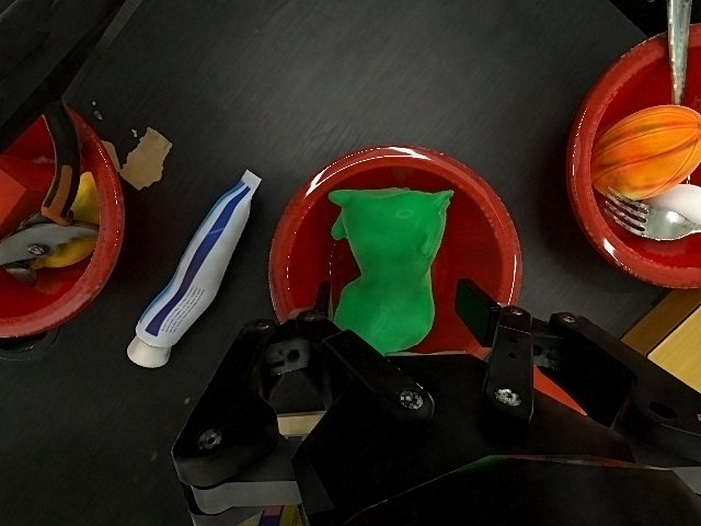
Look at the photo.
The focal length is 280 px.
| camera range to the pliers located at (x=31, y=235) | 7.7 in |
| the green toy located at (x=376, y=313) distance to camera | 7.0 in |
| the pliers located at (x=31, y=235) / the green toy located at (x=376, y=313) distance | 9.8 in |
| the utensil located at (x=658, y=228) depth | 8.0 in |
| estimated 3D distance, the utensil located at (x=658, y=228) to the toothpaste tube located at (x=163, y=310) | 14.7 in |
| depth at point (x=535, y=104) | 9.2 in |
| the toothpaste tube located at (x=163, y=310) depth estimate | 8.3 in |
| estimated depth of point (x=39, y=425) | 9.9 in |
